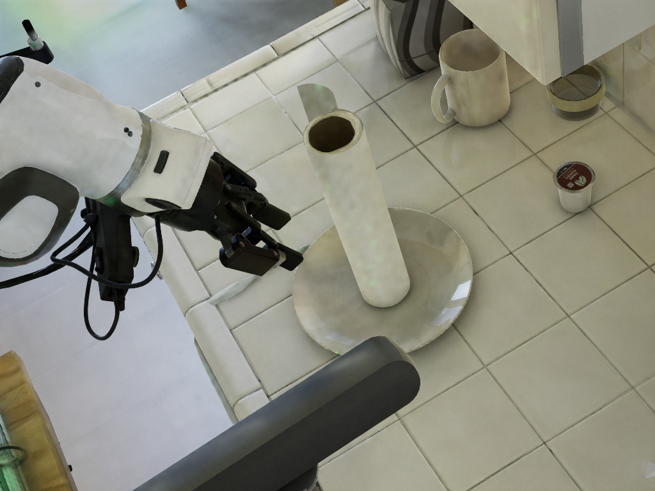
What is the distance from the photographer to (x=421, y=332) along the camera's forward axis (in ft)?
3.769

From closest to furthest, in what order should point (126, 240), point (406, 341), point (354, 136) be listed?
point (126, 240)
point (354, 136)
point (406, 341)

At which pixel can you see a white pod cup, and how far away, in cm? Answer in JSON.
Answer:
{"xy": [576, 187], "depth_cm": 118.1}

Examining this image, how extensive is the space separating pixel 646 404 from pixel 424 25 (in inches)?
23.30

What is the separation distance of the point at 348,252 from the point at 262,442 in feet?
2.097

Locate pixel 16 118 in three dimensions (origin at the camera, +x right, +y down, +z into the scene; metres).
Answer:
(-0.245, -0.100, 0.794)

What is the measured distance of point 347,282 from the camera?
122.5 cm

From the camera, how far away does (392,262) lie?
1133 mm

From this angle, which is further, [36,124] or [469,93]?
[469,93]

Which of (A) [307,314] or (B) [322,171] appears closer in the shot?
(B) [322,171]

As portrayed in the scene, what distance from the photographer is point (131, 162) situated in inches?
33.71

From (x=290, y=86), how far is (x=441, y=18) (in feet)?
0.809

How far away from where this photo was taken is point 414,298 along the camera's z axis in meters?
1.188

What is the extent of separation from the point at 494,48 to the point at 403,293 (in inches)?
14.19

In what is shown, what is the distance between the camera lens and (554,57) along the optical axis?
0.690 meters

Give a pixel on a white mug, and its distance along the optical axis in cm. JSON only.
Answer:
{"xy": [476, 96], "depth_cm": 129.0}

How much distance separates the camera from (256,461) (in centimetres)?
48.6

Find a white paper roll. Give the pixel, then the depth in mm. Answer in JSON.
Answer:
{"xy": [379, 256], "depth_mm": 1112}

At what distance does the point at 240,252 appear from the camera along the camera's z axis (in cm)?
92.4

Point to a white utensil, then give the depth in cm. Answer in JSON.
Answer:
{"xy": [238, 288], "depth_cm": 126.2}

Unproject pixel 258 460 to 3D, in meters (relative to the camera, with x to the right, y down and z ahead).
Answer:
(-0.033, 0.104, 0.486)
